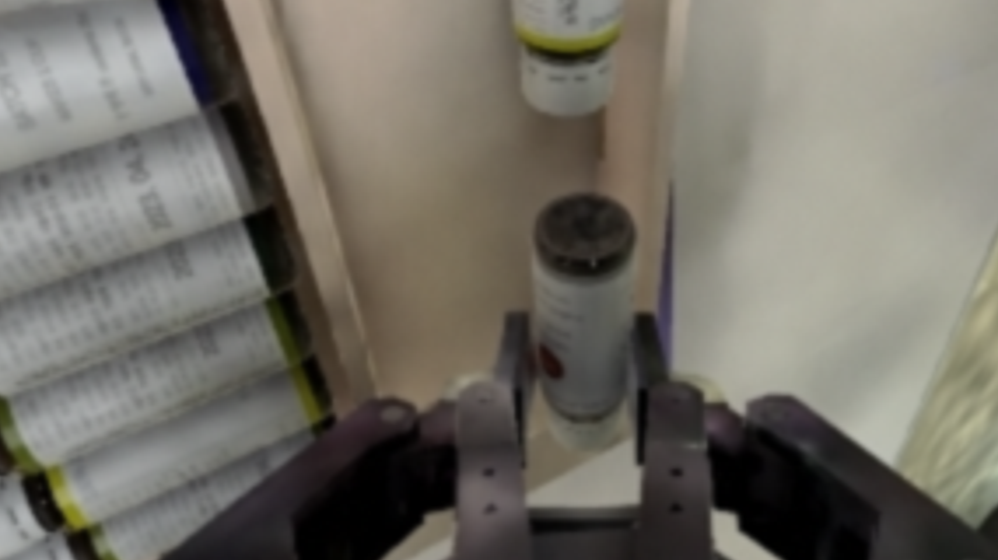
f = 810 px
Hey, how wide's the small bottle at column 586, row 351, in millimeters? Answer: It's about 23 mm across.
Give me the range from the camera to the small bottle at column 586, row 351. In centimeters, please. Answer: That's 19.1 cm.
